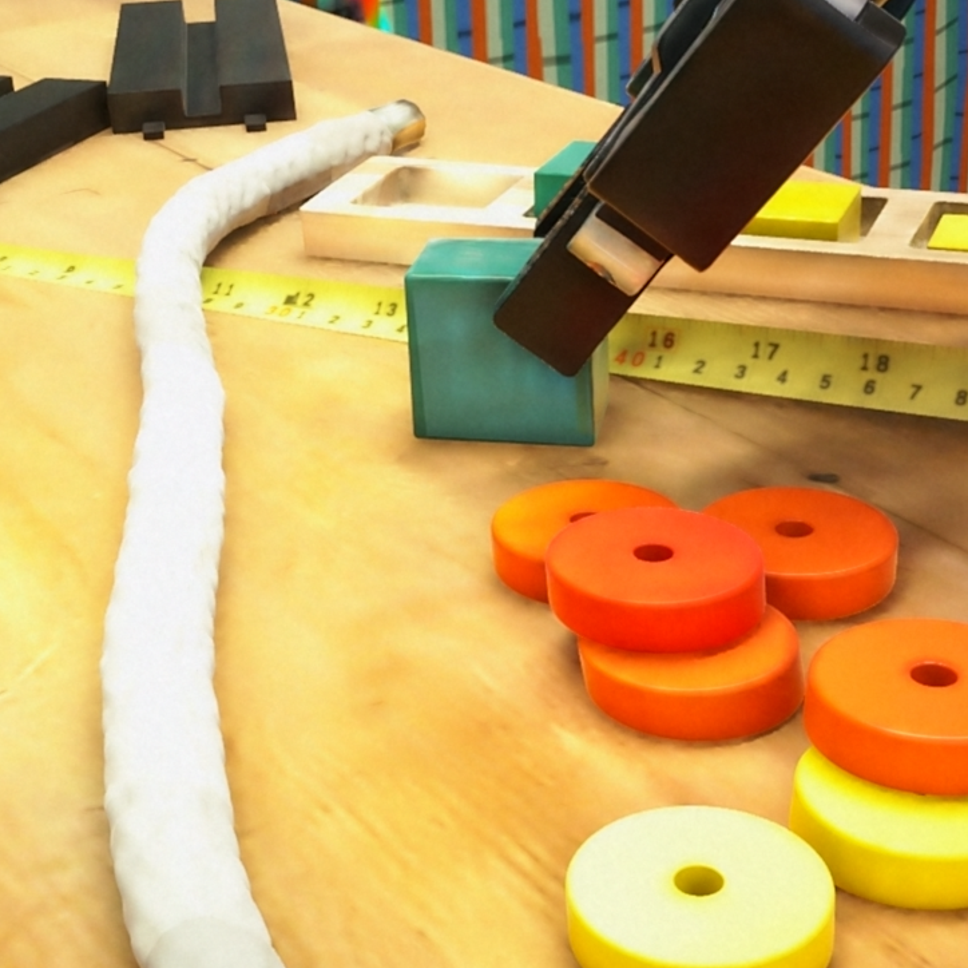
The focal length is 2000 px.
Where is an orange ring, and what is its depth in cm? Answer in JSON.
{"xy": [859, 714], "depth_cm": 29.0}
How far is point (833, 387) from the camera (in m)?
0.435
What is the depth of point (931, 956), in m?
0.271
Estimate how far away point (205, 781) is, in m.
0.296
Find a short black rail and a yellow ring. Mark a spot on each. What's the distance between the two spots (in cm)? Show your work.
Short black rail: pixel (211, 82), depth ~ 72.6 cm
Yellow ring: pixel (667, 913), depth ~ 26.6 cm
Gap across the image ~ 22.3 cm
Depth gap = 72.6 - 26.6 = 46.0 cm
Total distance = sqrt(gap across the image**2 + depth gap**2) = sqrt(22.3**2 + 46.0**2) = 51.1 cm
